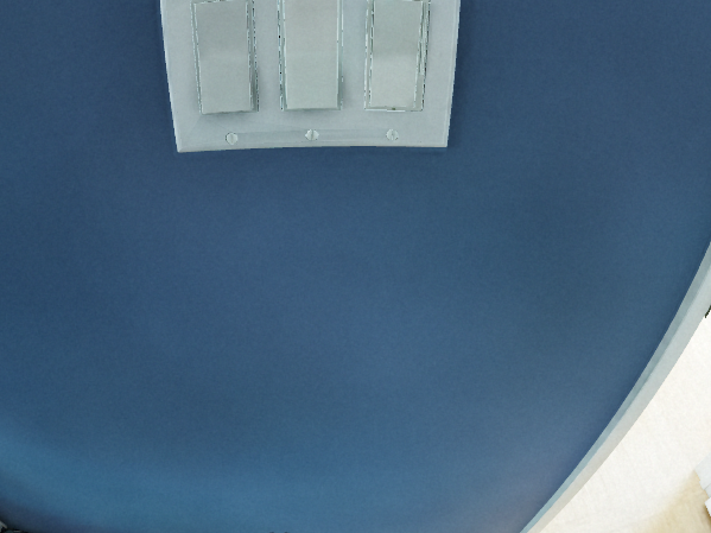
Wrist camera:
[request] The wall light switch located at (x=439, y=45) is how far from the switch paddle located at (x=215, y=57) in cm? Reply in plain English.
[reply] The vector from the switch paddle located at (x=215, y=57) to the wall light switch located at (x=439, y=45) has a length of 12.1 cm.
[request] Tell me the distance from the camera to the switch paddle located at (x=215, y=57). Use cm. Reply in plain English.
[reply] The depth of the switch paddle located at (x=215, y=57) is 20.8 cm.
[request] What's the as-the-crow-flies distance from the spot at pixel (x=245, y=49) to the spot at pixel (x=230, y=20) in cm? Reply in plain English.
[reply] The spot at pixel (x=230, y=20) lies at a distance from the spot at pixel (x=245, y=49) of about 1.7 cm.
[request] How far away from the viewer does the wall light switch located at (x=439, y=45) sit in cm? Reply in plain English.
[reply] The wall light switch located at (x=439, y=45) has a depth from the camera of 21.8 cm.
[request] If you stretched a string from the spot at pixel (x=177, y=55) straight to the spot at pixel (x=366, y=48), how long would it be in cm? Reply in plain English.
[reply] The straight-line distance between the spot at pixel (x=177, y=55) and the spot at pixel (x=366, y=48) is 10.2 cm.
